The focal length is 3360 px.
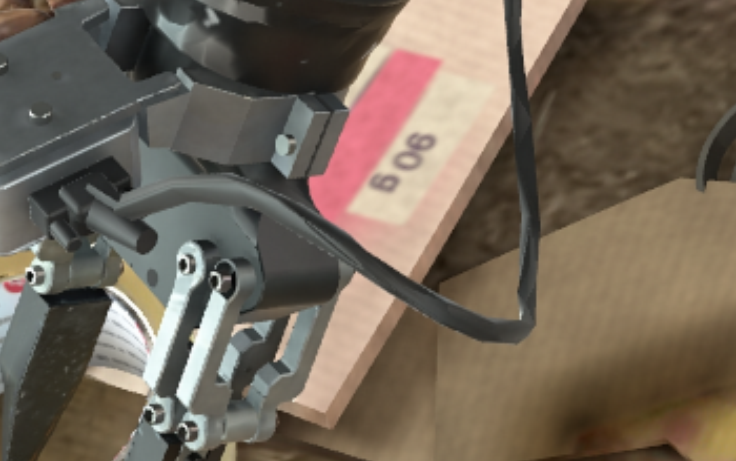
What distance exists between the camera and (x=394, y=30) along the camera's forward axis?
4.421 ft

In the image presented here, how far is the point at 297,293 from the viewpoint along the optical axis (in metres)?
0.797

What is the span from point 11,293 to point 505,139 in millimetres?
425

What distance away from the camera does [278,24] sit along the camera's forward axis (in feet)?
2.515

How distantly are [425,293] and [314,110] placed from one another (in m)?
0.112

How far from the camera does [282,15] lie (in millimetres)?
766

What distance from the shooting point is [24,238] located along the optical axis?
0.768 metres

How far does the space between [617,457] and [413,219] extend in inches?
5.04

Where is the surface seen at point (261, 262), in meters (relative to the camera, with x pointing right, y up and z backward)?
(-0.025, -0.007, -0.789)

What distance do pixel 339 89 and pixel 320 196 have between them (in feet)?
1.699

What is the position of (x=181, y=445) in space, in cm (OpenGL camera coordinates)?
(-4.6, -5.3, -82.8)

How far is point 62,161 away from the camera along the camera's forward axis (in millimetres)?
760

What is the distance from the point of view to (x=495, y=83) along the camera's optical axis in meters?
1.321

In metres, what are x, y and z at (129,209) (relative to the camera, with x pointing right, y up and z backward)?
(-0.053, 0.005, -0.745)

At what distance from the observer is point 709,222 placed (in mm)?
1274

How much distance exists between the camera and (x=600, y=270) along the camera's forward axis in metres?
1.273

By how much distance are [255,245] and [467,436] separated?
469 millimetres

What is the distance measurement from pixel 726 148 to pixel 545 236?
0.258 ft
